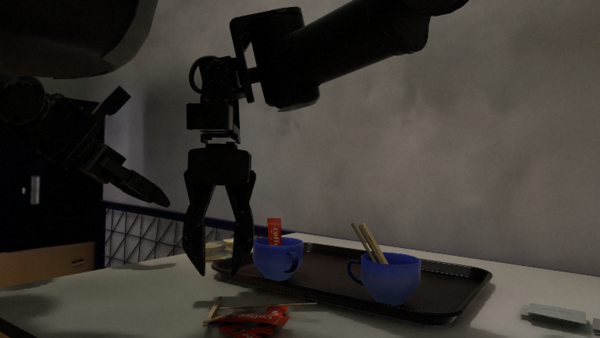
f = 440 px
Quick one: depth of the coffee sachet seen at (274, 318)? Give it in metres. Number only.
0.509

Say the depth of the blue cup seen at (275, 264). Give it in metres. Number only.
0.698

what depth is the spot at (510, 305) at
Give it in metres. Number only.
0.640

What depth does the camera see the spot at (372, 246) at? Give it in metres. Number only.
0.672

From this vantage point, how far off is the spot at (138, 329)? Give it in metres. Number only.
0.503

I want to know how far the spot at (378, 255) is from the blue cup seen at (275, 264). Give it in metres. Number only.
0.165

